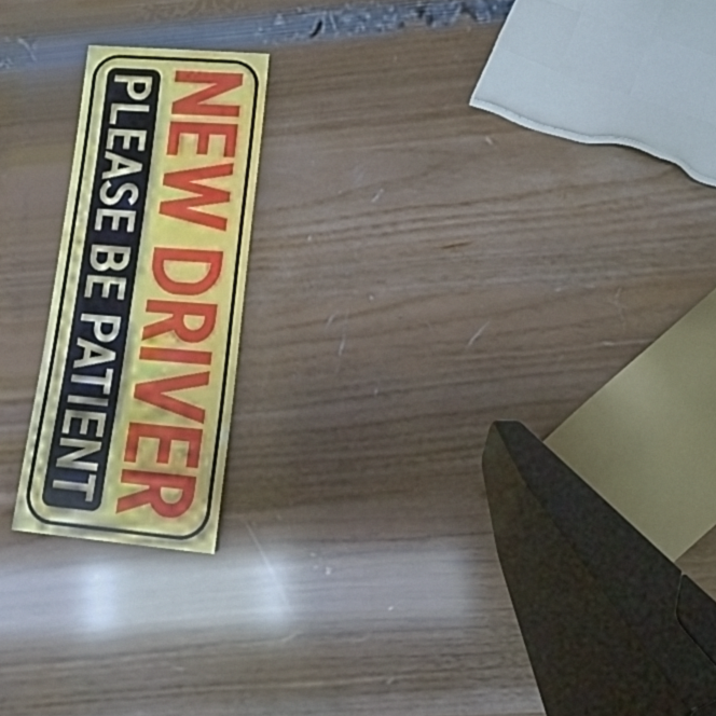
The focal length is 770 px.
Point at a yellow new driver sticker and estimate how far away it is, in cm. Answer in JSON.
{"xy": [138, 321], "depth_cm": 40.0}
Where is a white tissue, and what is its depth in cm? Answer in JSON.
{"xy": [701, 99], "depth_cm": 40.5}
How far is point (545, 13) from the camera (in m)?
0.418
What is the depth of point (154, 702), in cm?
36.4
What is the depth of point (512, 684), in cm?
35.6
